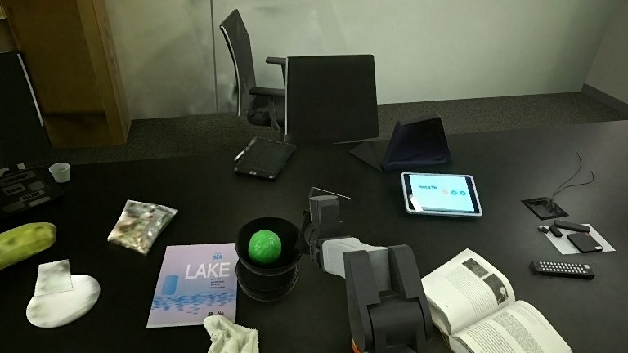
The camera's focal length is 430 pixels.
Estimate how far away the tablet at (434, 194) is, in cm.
156.3
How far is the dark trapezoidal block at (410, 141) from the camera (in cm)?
176.4
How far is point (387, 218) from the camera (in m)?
1.47
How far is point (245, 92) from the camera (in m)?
2.82
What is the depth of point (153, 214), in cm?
140.1
